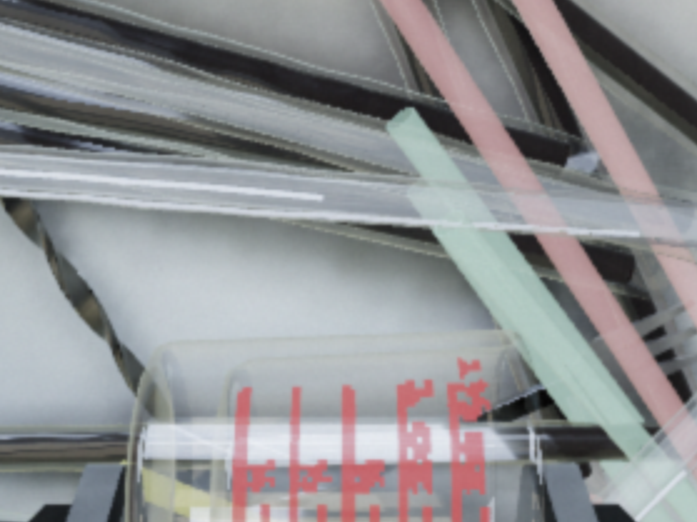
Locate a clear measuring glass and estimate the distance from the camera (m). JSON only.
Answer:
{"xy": [261, 455], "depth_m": 0.126}

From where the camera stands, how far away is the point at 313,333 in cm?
21.4

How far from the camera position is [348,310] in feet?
0.697

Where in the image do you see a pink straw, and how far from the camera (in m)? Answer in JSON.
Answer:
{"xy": [488, 136], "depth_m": 0.175}

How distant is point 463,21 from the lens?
0.636 ft

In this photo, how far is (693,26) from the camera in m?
0.196

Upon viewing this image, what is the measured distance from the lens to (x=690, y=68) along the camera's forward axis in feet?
0.653

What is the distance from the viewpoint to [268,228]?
205mm

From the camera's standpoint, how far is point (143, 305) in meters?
0.210
